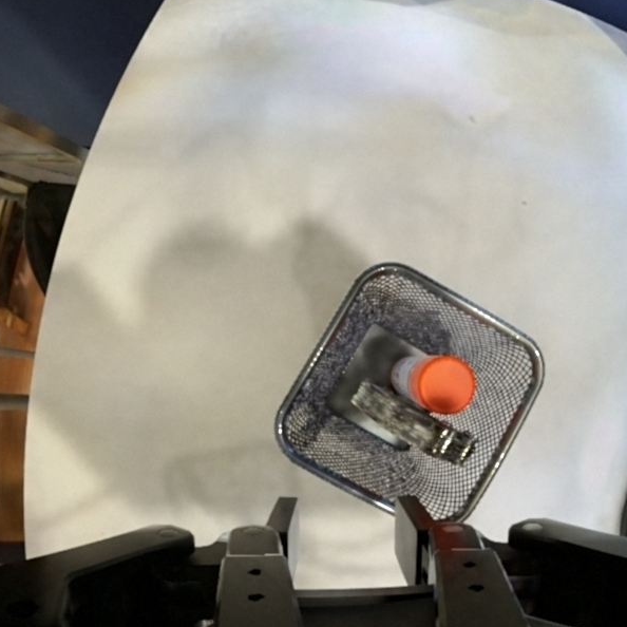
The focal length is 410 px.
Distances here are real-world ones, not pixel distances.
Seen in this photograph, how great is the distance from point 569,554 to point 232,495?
255 mm

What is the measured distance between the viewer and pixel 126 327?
11.69 inches

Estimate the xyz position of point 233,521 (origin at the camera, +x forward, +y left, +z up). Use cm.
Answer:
(27.3, 6.1, -15.4)

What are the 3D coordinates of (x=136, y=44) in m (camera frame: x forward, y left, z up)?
(0.534, 0.296, 0.444)

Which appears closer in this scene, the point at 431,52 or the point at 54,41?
the point at 431,52

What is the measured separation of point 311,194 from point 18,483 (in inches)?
55.41

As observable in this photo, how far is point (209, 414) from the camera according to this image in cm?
28.4

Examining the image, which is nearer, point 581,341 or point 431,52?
point 581,341

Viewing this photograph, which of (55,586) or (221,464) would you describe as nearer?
(55,586)

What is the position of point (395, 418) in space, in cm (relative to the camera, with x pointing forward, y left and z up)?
(21.1, -4.4, -5.6)

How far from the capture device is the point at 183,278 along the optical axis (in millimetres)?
297

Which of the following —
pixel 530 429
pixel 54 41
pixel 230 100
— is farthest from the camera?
pixel 54 41

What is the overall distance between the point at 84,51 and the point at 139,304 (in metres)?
0.587

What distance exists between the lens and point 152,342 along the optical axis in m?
0.294

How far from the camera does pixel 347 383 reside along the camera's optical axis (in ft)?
0.907

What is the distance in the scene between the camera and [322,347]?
0.565ft

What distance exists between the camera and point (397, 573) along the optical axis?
0.848ft

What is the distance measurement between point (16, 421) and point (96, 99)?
1018 mm

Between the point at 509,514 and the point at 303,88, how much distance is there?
1.238ft

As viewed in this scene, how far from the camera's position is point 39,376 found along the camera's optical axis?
0.300m

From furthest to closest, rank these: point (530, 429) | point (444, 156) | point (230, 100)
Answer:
point (230, 100)
point (444, 156)
point (530, 429)

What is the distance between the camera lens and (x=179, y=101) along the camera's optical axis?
31.7 centimetres

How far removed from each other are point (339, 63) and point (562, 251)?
24.2 cm
